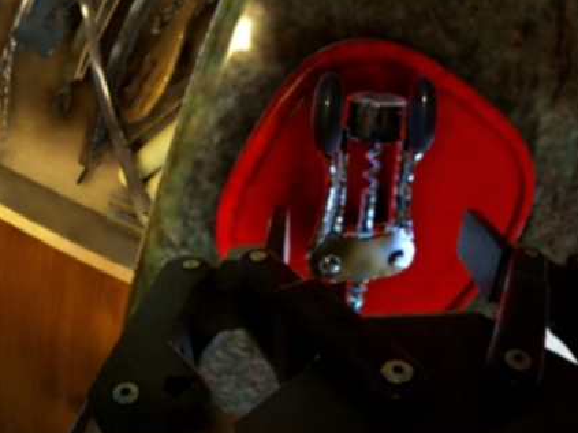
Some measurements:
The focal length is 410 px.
Please report the distance between the lens and the metal whisk seen at x=4, y=56. A rough figure will do. Spell it out.
thirty-three centimetres

Quick one: the surface at x=392, y=82 nearer the lens than the flat kitchen utensil seen at x=43, y=45?
yes

what is distance of the surface at x=156, y=347 to the camera
A rough figure will do. Spell it out.
eight centimetres

What depth does the camera see the surface at x=399, y=17 at? A rough figure will do. Spell it out.
eighteen centimetres

Estimate the camera's range to the surface at x=55, y=365. A rough figure will do. Spell it out.
one hundred sixty-three centimetres

